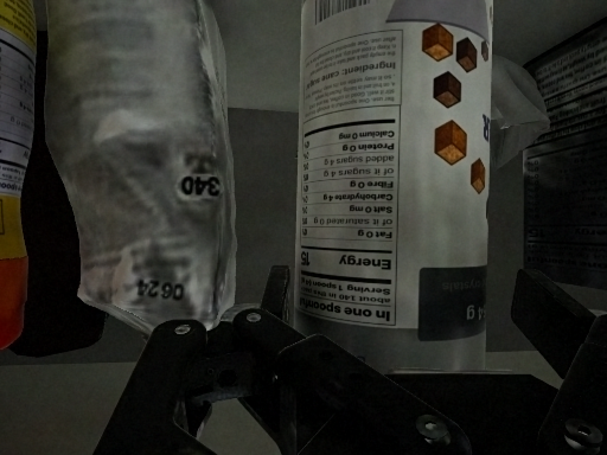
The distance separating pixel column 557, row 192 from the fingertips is sixteen centimetres.
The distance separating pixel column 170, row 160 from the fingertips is eleven centimetres.
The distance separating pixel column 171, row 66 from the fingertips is thirteen centimetres.
